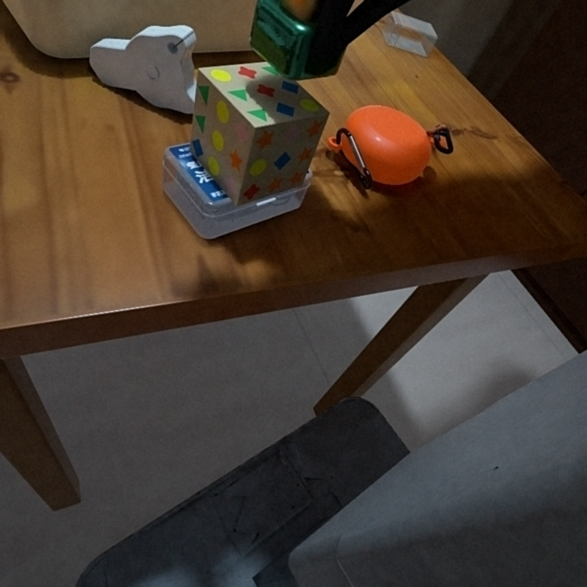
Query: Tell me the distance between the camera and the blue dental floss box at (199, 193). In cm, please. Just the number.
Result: 25.2
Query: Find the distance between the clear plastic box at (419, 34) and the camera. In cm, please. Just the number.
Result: 55.2
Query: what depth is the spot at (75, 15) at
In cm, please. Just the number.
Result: 31.6
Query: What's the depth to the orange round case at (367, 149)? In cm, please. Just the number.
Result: 34.0
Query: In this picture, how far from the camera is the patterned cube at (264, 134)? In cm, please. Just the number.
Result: 22.1
